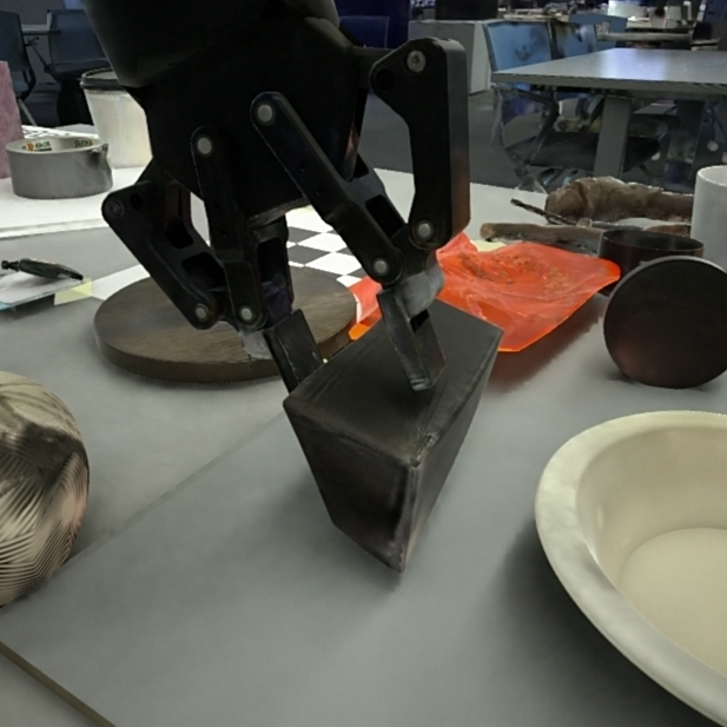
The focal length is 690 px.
| true distance the spot at pixel (285, 277) to the spot at pixel (231, 436) | 12 centimeters |
| sensor-to-black box @ (389, 469) distance | 23 centimeters |
| camera depth of the grey duct tape roll @ (73, 163) | 72 centimeters |
| the spot at pixel (470, 580) distance from viewpoint | 25 centimeters |
| the spot at pixel (14, 721) distance from lens | 21 centimeters |
| estimated depth of the spot at pixel (682, 718) | 21 centimeters |
| camera-to-spot at pixel (285, 277) distance | 26 centimeters |
